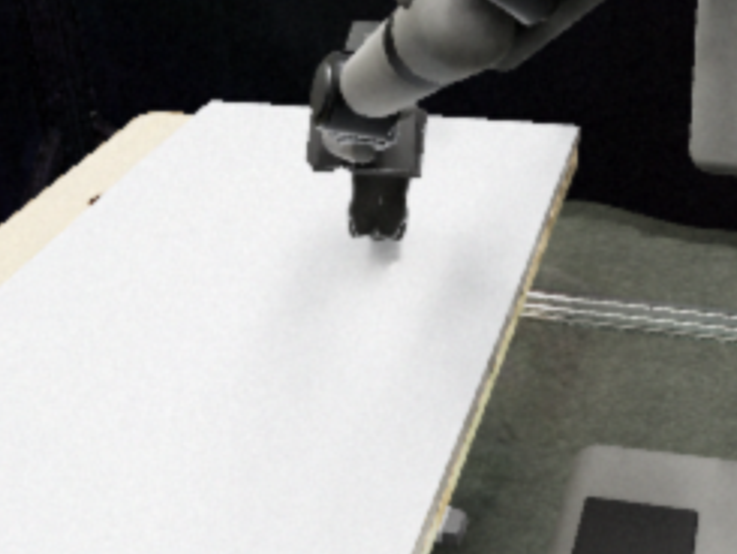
Operator: Estimate the extra distance from the camera to the surface at (708, 413) compared with the white board at (263, 465). Round it.
Robot: approx. 3 feet
Operator: depth of the surface at (530, 513)
Round it.
Robot: approx. 6 feet
Operator: I need to know if the surface at (699, 368) is closer than 14 feet to the camera. Yes or no?
Robot: yes
